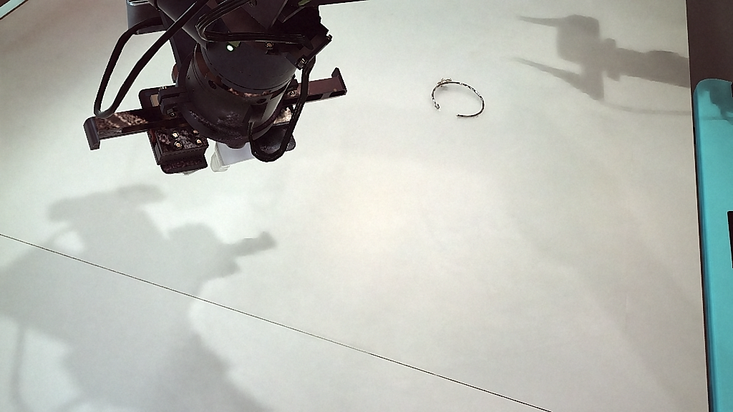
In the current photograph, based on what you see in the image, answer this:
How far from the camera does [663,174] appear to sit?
79.8 centimetres

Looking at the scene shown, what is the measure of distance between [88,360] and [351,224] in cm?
23.3

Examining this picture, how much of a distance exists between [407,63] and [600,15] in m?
0.31

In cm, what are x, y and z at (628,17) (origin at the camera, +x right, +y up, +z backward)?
(33.1, 23.8, -105.0)

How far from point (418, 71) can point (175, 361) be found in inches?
17.48

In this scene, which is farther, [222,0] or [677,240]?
[677,240]

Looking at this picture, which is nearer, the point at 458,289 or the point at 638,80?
the point at 458,289

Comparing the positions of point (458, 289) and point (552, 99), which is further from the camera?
point (552, 99)

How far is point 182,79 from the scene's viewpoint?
49.7 centimetres

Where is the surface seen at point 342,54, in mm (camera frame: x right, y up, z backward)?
(-25, 160, -877)

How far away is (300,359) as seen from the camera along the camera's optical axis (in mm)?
566

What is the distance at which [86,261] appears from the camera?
604mm

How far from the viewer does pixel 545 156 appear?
79.2cm

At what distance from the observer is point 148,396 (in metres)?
0.53

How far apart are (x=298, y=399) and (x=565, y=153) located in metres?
0.39

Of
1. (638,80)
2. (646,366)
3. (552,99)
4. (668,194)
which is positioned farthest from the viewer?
(638,80)

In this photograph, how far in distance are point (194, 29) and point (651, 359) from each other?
40.8 centimetres

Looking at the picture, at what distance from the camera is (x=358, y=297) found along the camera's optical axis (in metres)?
0.62

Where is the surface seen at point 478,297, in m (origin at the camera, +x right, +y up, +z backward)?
(0.086, -0.070, -0.636)

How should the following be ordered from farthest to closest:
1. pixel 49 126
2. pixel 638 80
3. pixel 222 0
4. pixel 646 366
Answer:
pixel 638 80 → pixel 49 126 → pixel 646 366 → pixel 222 0

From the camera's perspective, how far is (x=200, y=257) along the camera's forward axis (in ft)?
2.05

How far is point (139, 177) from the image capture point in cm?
68.2

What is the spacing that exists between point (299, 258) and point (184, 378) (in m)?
0.14
